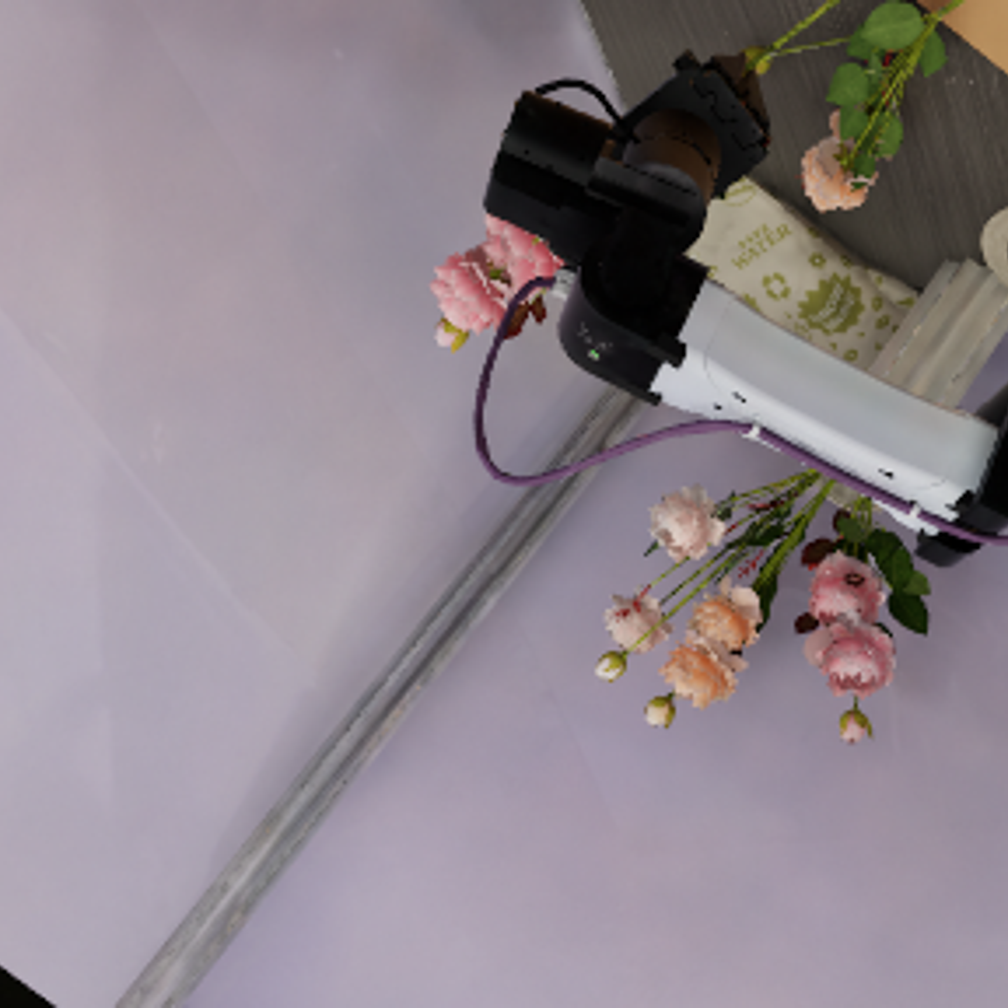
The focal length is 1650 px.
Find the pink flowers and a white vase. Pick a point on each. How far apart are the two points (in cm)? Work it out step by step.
Pink flowers: at (855, 582), depth ≈ 123.1 cm
White vase: at (929, 334), depth ≈ 140.5 cm
Difference in the image plane ≈ 22.3 cm
Depth difference = 140.5 − 123.1 = 17.4 cm
Total distance = √(difference in the image plane² + depth difference²) = √(22.3² + 17.4²) = 28.3 cm
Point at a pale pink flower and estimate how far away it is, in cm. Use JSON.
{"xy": [635, 628], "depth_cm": 133.2}
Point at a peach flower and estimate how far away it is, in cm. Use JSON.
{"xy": [848, 162], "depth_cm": 131.9}
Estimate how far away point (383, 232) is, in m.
1.417
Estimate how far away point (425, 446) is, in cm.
151.6
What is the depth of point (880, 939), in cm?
121.4
